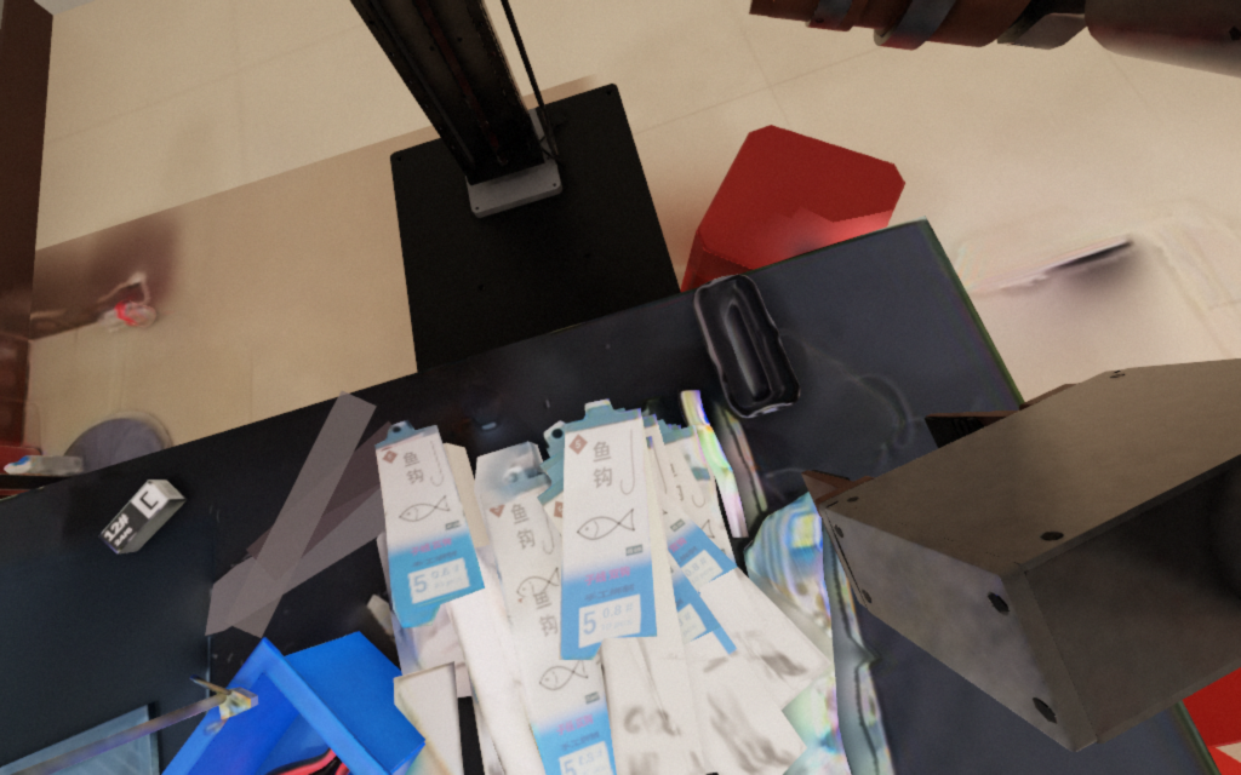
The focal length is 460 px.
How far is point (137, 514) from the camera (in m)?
0.396
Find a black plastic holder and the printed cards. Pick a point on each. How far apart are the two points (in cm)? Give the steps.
Black plastic holder: at (772, 383), depth ≈ 35.1 cm
Printed cards: at (644, 702), depth ≈ 28.3 cm
Offset in the image plane ≈ 22.1 cm
Depth offset = 35.1 - 28.3 = 6.8 cm
Straight-line distance = sqrt(offset in the image plane^2 + depth offset^2) = sqrt(22.1^2 + 6.8^2) = 23.1 cm
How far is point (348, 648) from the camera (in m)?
0.338
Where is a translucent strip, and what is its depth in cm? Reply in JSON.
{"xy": [333, 545], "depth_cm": 38.0}
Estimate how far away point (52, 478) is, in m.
1.143
